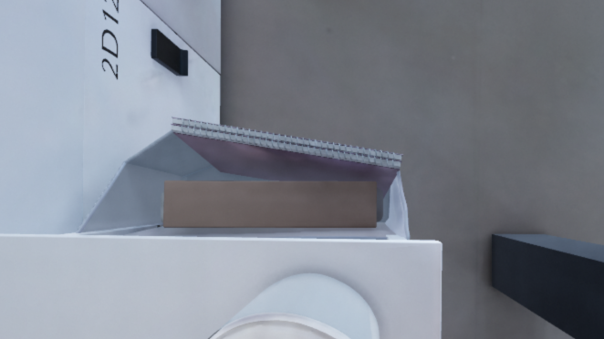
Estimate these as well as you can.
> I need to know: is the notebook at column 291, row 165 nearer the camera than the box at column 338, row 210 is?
No.
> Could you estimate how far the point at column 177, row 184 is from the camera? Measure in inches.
20.3 inches.
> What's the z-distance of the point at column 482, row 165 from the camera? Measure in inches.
38.7 inches.
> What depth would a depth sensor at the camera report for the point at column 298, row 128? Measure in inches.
41.7 inches.
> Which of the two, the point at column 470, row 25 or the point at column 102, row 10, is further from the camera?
The point at column 470, row 25.
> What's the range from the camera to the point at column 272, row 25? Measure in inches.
43.0 inches.
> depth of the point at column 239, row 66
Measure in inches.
43.2 inches.
